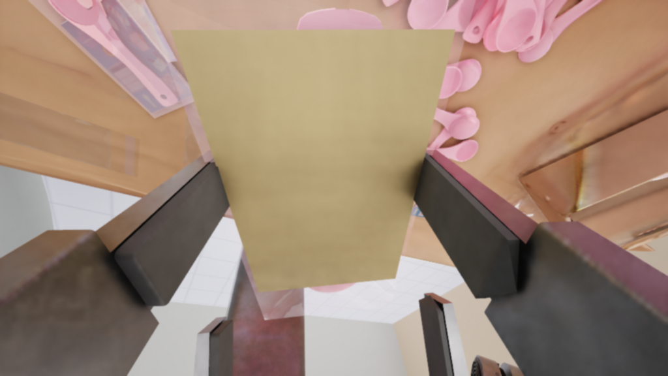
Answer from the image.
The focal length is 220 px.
### Tell me which of pixel (595, 227) and the clear plastic bag at pixel (85, 143) is more distant from the lens.
pixel (595, 227)

### What's the spatial distance between the pink spoon at pixel (464, 150) and pixel (10, 358)? (in mm) Number only.
413

### Hey, which is nearer the camera, pixel (522, 47) or the pink spoon at pixel (464, 150)?
pixel (522, 47)

### Distance from camera to pixel (177, 235): does it exceed 30 mm?
Yes

